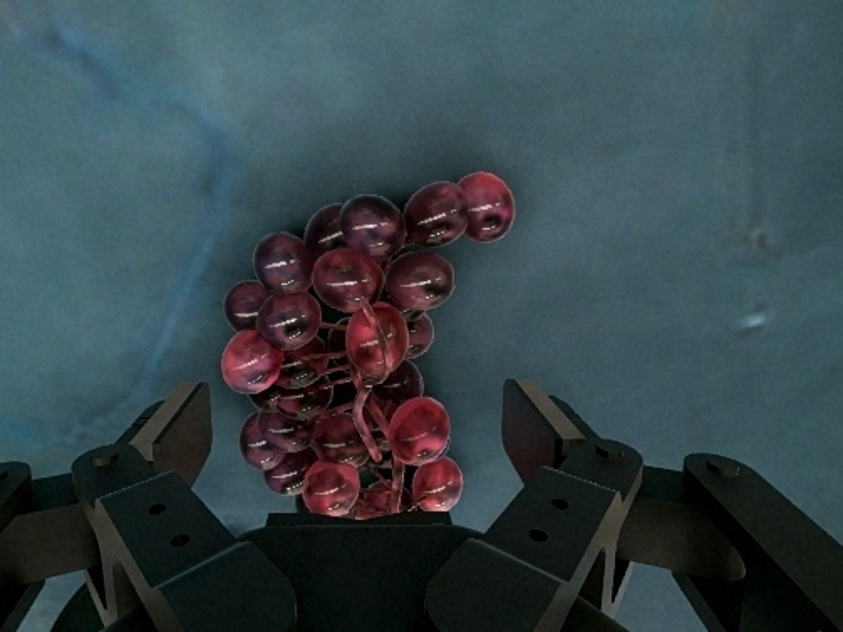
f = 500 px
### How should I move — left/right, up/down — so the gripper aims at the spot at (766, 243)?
5.1 inches to the right; 1.8 inches up

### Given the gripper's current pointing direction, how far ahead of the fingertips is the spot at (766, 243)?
0.5 inches

